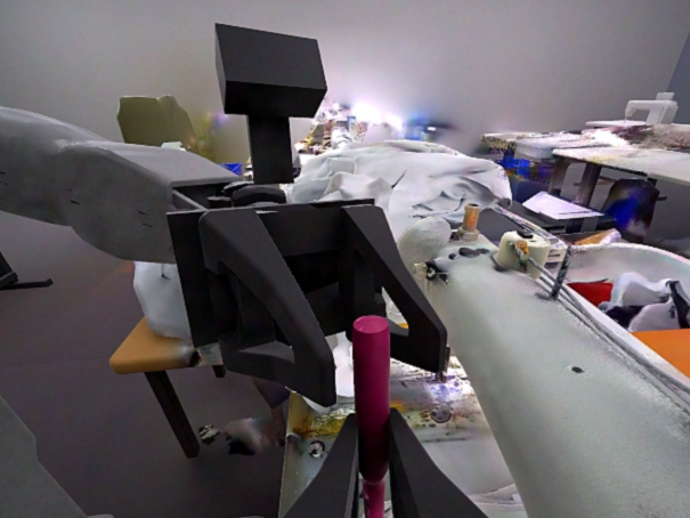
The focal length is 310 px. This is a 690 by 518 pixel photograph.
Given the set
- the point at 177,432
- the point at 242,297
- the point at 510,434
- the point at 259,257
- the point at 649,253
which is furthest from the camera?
the point at 177,432

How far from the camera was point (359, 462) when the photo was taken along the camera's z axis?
0.318 feet

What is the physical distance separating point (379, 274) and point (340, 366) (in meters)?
0.30

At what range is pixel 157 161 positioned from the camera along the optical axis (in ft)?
0.84

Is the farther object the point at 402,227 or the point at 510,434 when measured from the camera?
the point at 402,227

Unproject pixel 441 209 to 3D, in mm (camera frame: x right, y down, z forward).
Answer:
(280, -143, 880)

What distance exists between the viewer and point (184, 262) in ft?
0.46

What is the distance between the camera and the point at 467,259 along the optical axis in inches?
10.67

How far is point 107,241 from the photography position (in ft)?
0.87

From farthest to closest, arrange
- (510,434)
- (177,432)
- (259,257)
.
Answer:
(177,432), (510,434), (259,257)

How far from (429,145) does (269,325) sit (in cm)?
101.8

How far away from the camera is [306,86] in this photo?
134mm

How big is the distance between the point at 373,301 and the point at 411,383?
0.31 m

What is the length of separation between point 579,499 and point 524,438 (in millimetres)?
36

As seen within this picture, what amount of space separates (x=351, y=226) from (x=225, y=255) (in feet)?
0.17

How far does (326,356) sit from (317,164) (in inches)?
39.36

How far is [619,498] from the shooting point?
114mm

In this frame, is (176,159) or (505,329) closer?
(505,329)

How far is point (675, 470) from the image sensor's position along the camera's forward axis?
11.6 cm

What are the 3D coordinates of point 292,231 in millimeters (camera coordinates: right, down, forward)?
(-23, -12, 137)

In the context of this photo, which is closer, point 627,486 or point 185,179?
point 627,486

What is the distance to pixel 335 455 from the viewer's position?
2.98 inches

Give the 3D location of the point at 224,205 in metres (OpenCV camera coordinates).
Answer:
(-0.091, -0.040, 0.238)
